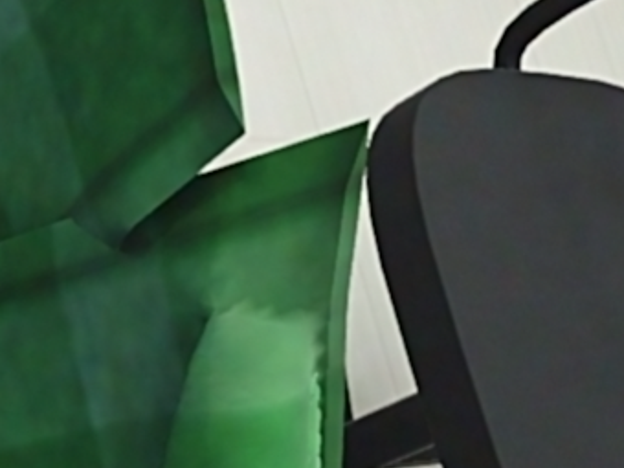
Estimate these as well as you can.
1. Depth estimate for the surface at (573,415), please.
130 centimeters
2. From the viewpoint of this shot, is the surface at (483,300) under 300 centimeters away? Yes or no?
yes
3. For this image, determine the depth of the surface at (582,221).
141 centimeters
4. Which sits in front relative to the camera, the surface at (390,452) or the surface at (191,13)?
the surface at (191,13)
